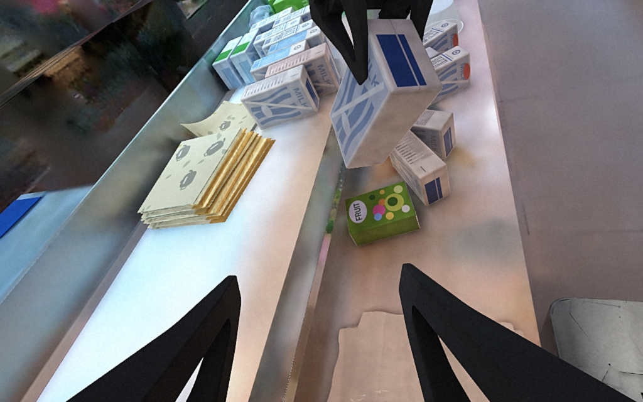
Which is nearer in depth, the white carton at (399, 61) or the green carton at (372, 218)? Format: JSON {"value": "white carton"}
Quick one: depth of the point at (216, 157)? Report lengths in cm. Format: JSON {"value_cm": 43.4}
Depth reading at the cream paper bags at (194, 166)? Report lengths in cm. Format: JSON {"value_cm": 44.3}
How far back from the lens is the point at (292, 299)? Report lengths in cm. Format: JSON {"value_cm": 28.3}
